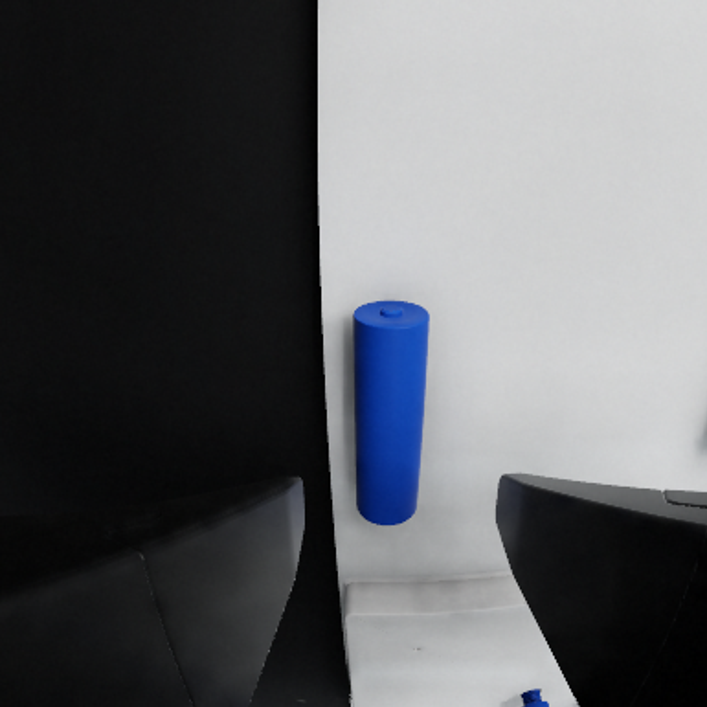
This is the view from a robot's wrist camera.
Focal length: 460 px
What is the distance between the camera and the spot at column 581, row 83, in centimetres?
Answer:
7.1 centimetres
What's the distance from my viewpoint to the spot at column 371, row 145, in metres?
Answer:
0.079 metres
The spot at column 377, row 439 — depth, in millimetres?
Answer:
91 millimetres
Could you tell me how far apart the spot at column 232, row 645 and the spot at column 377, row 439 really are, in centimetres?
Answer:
5.1 centimetres
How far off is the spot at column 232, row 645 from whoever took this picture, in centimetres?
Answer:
4.7 centimetres
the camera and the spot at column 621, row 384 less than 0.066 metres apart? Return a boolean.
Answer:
False
